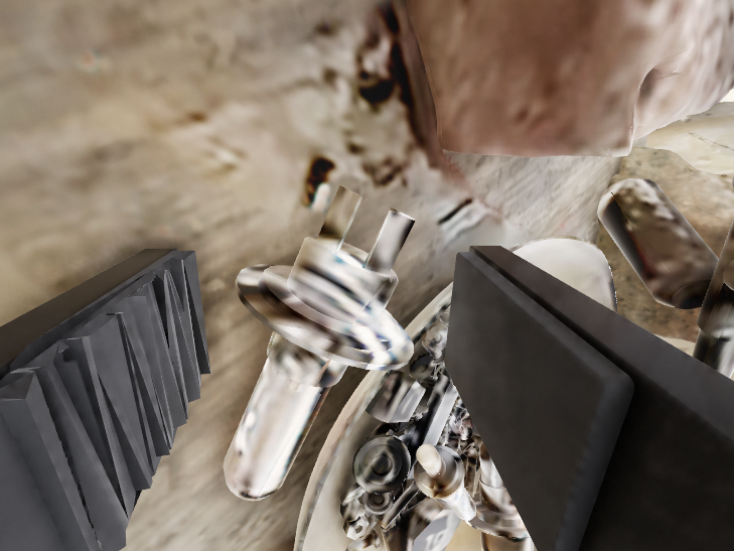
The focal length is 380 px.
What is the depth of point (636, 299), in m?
0.217
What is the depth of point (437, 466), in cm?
12.4
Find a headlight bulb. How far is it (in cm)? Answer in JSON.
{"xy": [312, 336], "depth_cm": 6.7}
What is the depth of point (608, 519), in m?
0.039
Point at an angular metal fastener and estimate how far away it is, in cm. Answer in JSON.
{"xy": [417, 531], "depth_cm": 14.3}
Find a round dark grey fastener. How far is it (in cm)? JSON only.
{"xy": [387, 471], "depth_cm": 12.5}
